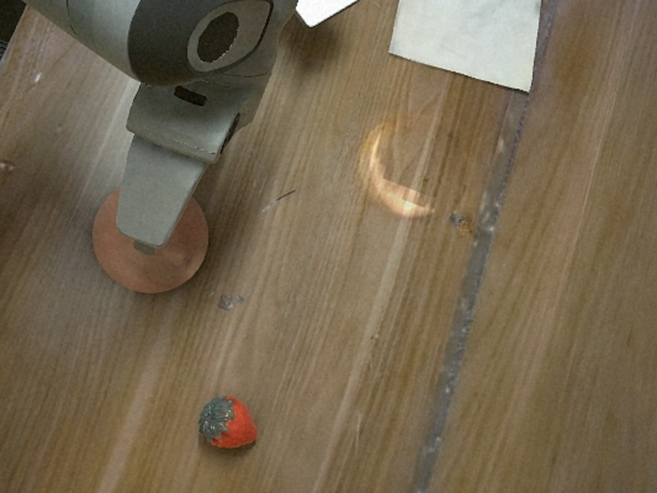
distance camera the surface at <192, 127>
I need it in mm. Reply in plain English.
I'd estimate 491mm.
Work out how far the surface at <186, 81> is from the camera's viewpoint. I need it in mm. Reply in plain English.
Around 443mm.
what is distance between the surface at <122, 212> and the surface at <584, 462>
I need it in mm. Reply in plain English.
They're about 496mm apart.
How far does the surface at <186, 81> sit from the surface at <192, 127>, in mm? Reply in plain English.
~52mm
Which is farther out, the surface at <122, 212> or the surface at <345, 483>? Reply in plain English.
The more distant is the surface at <345, 483>.
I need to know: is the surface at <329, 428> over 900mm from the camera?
No.
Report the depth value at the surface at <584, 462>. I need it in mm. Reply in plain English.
It's about 730mm away.
